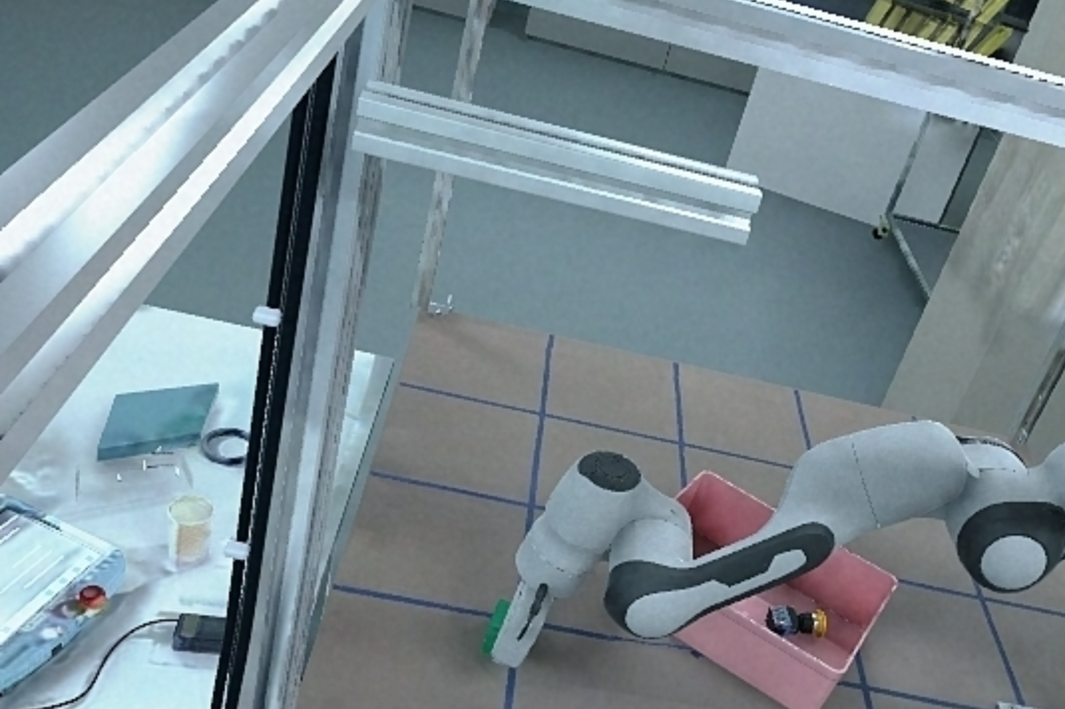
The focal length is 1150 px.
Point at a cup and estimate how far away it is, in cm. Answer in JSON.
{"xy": [194, 536], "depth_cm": 150.2}
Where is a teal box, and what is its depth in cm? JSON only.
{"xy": [188, 405], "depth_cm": 177.3}
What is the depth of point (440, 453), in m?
1.746
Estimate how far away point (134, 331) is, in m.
1.939
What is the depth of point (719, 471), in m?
1.902
